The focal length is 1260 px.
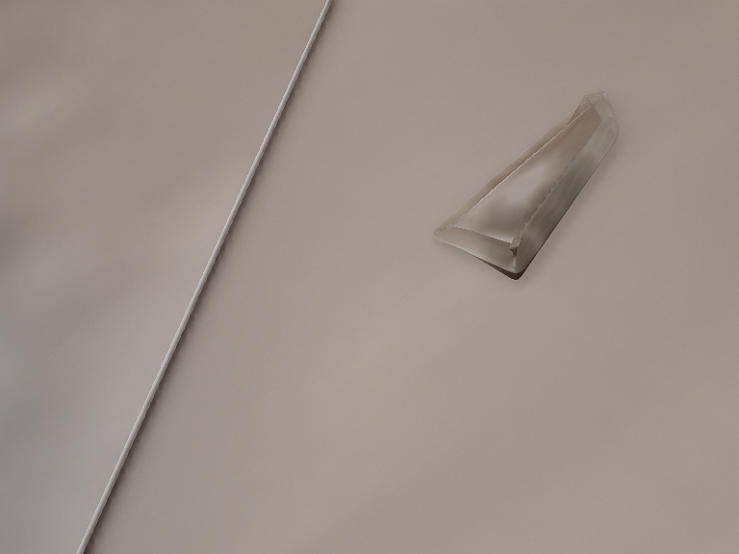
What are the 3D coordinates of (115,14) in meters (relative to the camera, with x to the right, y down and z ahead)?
(-0.061, -0.063, 0.300)

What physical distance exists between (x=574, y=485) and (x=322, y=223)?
0.253 feet

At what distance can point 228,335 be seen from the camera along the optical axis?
0.816 feet

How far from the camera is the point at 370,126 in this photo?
0.276 meters

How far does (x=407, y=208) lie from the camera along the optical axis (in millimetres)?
262

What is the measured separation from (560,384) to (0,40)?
158 mm

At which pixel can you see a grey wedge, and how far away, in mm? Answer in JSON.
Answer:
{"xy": [492, 218], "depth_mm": 250}

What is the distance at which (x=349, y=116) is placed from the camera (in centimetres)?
27.8

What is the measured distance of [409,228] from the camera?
259mm

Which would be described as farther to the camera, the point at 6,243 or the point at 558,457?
the point at 6,243

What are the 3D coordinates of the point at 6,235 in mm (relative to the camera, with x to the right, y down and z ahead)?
(-77, -9, 265)

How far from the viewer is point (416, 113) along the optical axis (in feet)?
0.908

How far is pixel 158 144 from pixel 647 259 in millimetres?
108

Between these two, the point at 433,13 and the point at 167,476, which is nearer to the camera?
the point at 167,476

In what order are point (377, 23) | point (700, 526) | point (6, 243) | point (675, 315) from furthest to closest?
point (377, 23)
point (6, 243)
point (675, 315)
point (700, 526)

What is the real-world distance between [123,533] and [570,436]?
0.083m

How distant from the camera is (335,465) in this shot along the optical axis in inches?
9.08

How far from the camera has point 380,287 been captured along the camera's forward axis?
25.2 centimetres
